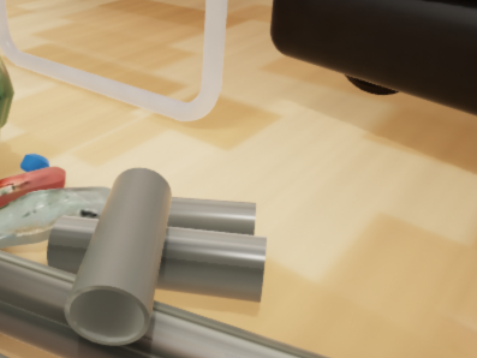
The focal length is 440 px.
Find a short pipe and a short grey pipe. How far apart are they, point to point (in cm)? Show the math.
Short pipe: at (213, 261), depth ≈ 20.3 cm
Short grey pipe: at (109, 270), depth ≈ 14.7 cm
Gap across the image ≈ 3.8 cm
Depth gap = 20.3 - 14.7 = 5.6 cm
Straight-line distance = √(gap across the image² + depth gap²) = √(3.8² + 5.6²) = 6.8 cm
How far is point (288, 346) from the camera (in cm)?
16.3
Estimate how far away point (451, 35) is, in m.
0.28
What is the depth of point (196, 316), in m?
0.17
